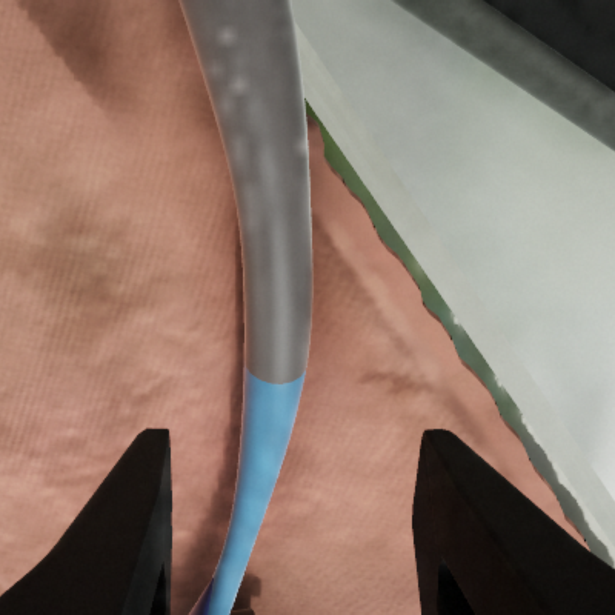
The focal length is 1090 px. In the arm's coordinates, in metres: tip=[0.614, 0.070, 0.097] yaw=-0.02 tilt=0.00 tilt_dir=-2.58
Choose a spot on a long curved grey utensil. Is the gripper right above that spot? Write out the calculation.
Long curved grey utensil: at (240, 86)
Spot straight below the gripper: (284, 350)
Gap right in the picture ≈ -0.007 m
Gap up in the picture ≈ 0.038 m
Picture right, in the arm's axes = (cos(yaw), sin(yaw)) = (cos(-0.02), sin(-0.02)) = (1.000, -0.020)
Picture up, in the arm's axes = (-sin(yaw), cos(yaw)) = (0.020, 1.000)
Move = gap right * picture right + gap up * picture up = -0.007 * (1.000, -0.020) + 0.038 * (0.020, 1.000) = (-0.006, 0.038) m
Goal = tip + move = (0.614, 0.070) + (-0.006, 0.038) = (0.608, 0.108) m
Length of the move = sqrt((-0.006)^2 + 0.038^2) = 0.038 m
Lined up (within 0.02 m)? 0.038 >= 0.02, so no
